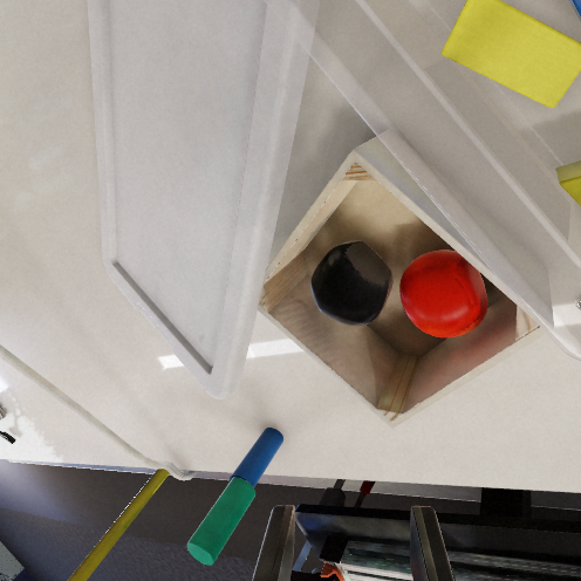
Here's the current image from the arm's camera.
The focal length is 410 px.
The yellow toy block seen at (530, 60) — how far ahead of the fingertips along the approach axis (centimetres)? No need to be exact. The yellow toy block seen at (530, 60): 8 centimetres.
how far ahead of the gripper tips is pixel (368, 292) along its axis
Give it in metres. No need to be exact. 0.12 metres from the fingertips.
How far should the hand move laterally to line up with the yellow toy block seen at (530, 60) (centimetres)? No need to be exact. 9 centimetres to the right, approximately.
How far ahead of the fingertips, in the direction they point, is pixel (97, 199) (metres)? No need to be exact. About 0.27 metres along the axis.
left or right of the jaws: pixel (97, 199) Going by the photo, left.
